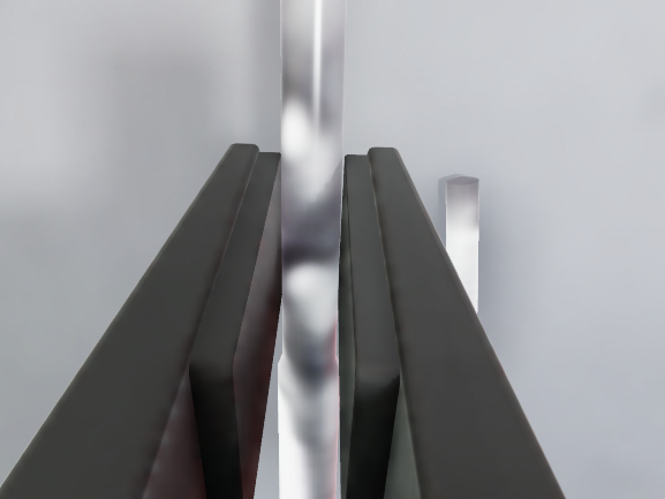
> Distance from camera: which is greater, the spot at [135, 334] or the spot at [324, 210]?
the spot at [324, 210]
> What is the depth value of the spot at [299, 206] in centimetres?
6.9cm
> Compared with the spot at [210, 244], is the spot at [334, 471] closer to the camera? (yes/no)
no
